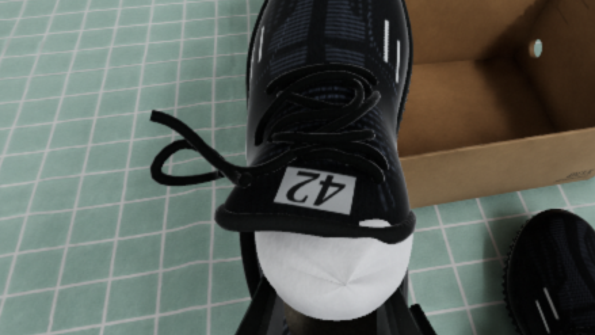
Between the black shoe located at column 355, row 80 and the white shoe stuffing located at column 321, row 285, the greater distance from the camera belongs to the black shoe.
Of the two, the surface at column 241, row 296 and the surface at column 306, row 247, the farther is the surface at column 241, row 296.
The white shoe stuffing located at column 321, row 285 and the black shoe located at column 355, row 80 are 0.08 metres apart.
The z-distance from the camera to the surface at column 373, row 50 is 0.16 metres.
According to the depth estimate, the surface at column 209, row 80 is 0.47 metres from the camera.
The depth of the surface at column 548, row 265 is 0.28 metres.
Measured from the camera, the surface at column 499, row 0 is 0.36 metres away.
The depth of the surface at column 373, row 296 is 0.09 metres.
